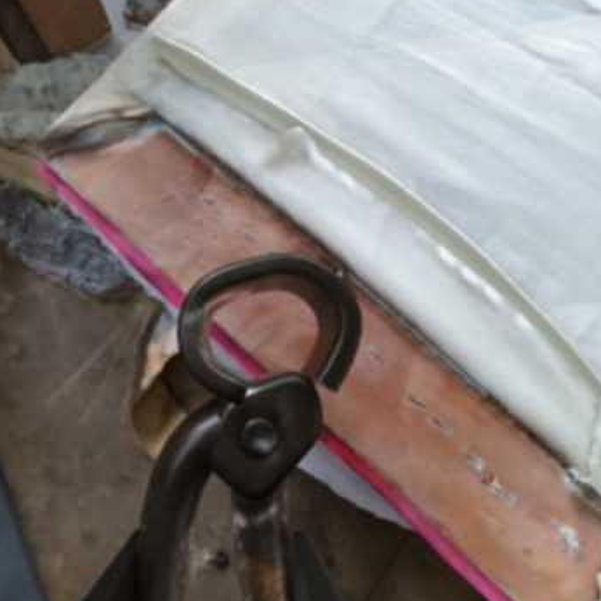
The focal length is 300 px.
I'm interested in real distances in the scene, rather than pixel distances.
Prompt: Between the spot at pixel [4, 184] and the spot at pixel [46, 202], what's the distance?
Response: 1.7 inches

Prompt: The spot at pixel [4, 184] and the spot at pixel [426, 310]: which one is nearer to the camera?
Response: the spot at pixel [426, 310]

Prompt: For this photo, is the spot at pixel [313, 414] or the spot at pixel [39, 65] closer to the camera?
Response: the spot at pixel [313, 414]

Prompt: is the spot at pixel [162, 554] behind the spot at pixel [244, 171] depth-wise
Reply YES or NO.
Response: NO

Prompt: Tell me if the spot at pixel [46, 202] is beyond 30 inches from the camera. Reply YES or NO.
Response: NO

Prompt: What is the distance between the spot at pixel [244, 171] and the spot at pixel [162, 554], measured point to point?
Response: 7.6 inches

